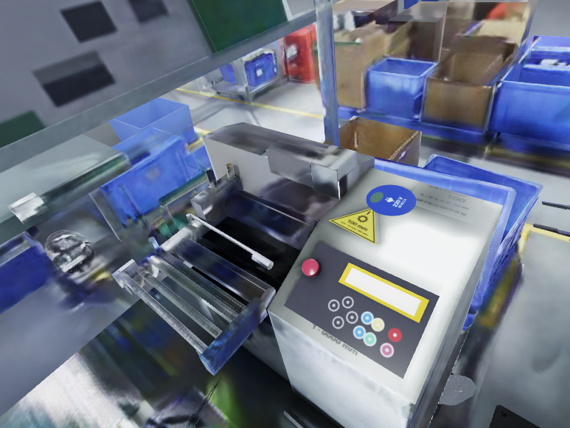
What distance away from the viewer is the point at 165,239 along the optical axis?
1.963 metres

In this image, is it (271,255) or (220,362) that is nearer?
(220,362)

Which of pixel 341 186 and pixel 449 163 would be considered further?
pixel 449 163

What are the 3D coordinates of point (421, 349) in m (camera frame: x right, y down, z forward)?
(0.140, 0.138, 0.355)

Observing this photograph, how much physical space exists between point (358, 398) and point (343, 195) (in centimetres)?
26.2

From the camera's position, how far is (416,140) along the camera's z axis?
62.23 inches

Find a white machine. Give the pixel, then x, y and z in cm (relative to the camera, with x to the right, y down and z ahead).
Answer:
[279, 253], at (-0.7, 6.3, 55.9)

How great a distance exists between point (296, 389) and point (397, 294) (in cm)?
29.7

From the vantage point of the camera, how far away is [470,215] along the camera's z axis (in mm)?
439

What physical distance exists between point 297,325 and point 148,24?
574mm

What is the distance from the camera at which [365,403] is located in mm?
418

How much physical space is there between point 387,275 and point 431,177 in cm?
72.0

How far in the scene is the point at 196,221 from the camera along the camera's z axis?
2.015ft

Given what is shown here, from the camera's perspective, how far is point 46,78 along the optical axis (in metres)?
0.523

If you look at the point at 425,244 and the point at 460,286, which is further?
the point at 425,244

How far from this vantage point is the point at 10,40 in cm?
49.1

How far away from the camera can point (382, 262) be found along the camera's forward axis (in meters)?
0.411

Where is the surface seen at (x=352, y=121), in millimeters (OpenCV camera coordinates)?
(351, -480, 1769)

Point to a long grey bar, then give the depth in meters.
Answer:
[289, 415], 0.567 meters
